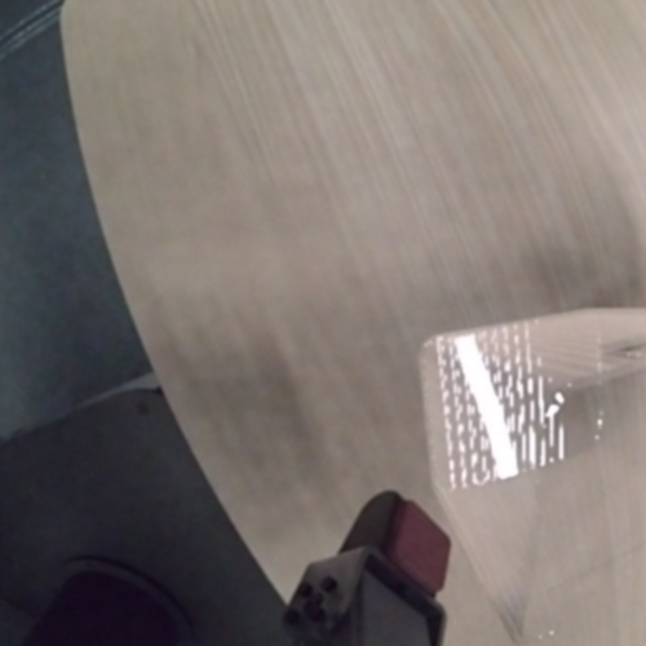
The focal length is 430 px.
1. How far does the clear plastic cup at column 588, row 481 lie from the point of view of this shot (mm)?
around 166 mm
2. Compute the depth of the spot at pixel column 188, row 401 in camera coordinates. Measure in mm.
around 186 mm
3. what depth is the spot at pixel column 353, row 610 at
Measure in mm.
around 75 mm
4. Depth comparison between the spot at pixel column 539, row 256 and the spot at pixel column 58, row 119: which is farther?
the spot at pixel column 58, row 119
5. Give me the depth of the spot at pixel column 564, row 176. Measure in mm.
around 182 mm
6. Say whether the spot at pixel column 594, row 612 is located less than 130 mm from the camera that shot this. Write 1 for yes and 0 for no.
0
